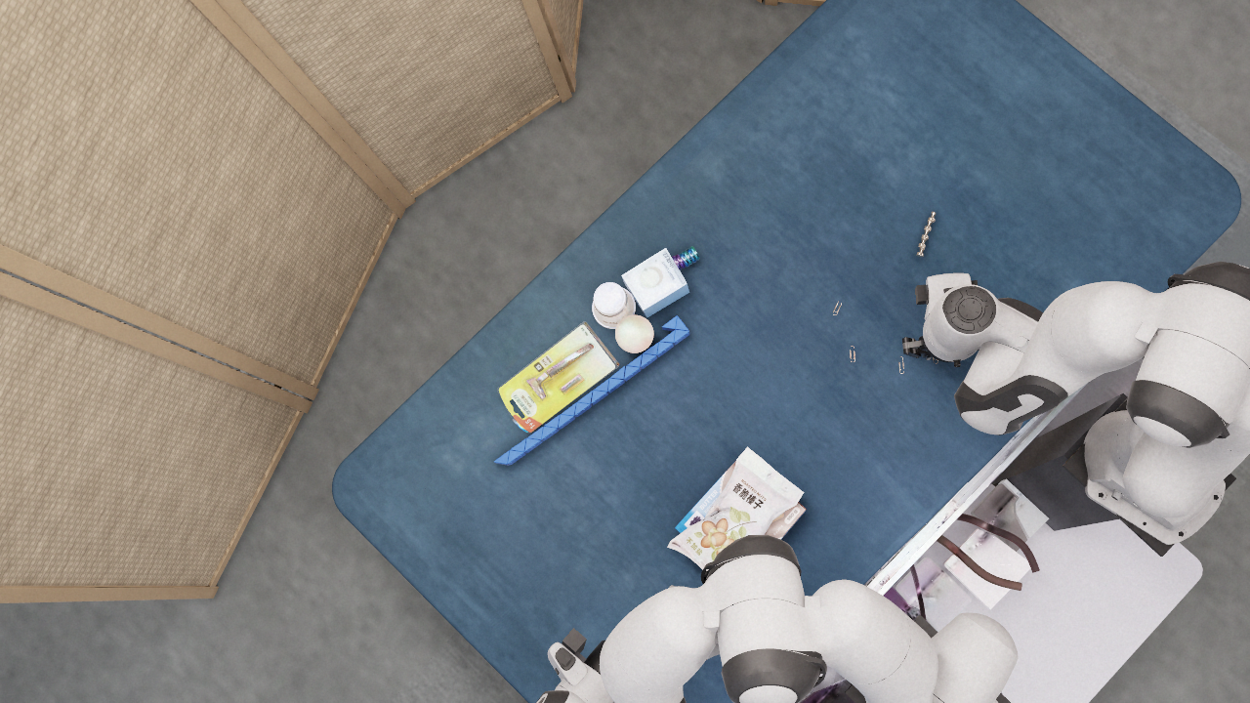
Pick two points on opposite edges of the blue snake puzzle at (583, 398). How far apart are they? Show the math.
True size ~ 38.5 cm
Edges: (496, 463), (684, 324)
Size in pixels = sqrt((684 - 496)**2 + (463 - 324)**2) = 234 px
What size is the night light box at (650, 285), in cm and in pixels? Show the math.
True size ~ 8.6 cm
Edges: (633, 296), (678, 269)
Size in pixels = sqrt((678 - 633)**2 + (296 - 269)**2) = 52 px
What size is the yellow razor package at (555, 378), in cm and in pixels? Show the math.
True size ~ 19.6 cm
Edges: (509, 414), (602, 343)
Size in pixels = sqrt((602 - 509)**2 + (414 - 343)**2) = 117 px
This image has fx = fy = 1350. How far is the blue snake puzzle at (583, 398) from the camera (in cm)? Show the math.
Distance from the camera = focal length * true size / size in pixels = 1350 * 38.5 / 234 = 222.1 cm
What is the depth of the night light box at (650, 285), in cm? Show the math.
Distance from the camera = focal length * true size / size in pixels = 1350 * 8.6 / 52 = 223.3 cm
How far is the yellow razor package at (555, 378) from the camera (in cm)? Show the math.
Distance from the camera = focal length * true size / size in pixels = 1350 * 19.6 / 117 = 226.2 cm
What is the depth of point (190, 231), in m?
2.24
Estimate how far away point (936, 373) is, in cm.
220.7
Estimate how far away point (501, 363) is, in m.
2.28
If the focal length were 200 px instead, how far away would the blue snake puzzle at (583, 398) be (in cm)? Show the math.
Distance from the camera = focal length * true size / size in pixels = 200 * 38.5 / 234 = 32.9 cm
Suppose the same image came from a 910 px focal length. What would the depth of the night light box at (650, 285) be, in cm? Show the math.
Distance from the camera = focal length * true size / size in pixels = 910 * 8.6 / 52 = 150.5 cm
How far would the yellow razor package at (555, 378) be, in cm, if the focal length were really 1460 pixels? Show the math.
Distance from the camera = focal length * true size / size in pixels = 1460 * 19.6 / 117 = 244.6 cm
